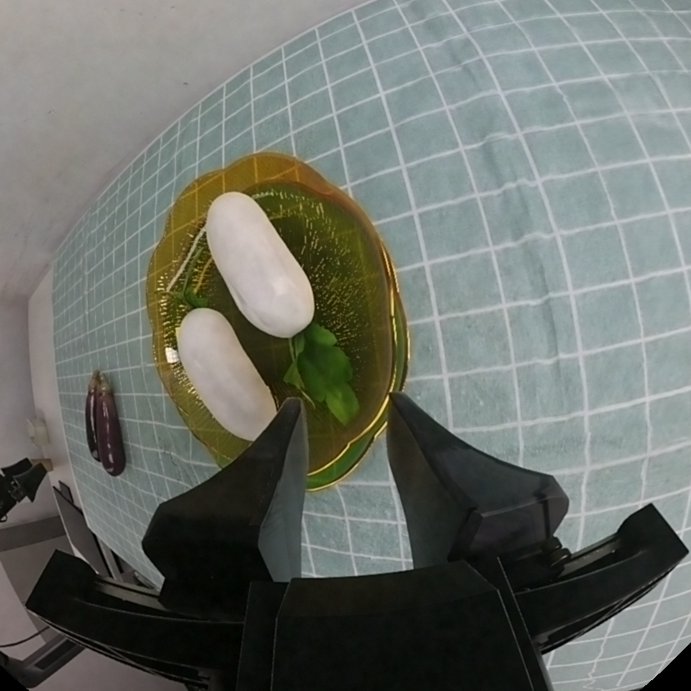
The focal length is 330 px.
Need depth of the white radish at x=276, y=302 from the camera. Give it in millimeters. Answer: 204 millimetres
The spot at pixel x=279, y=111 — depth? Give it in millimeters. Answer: 275 millimetres
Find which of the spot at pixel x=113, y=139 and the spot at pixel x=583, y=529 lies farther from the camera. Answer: The spot at pixel x=113, y=139
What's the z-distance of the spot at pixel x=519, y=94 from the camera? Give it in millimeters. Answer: 175 millimetres
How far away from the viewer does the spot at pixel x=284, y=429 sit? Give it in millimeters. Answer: 90 millimetres
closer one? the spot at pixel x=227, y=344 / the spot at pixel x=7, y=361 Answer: The spot at pixel x=227, y=344
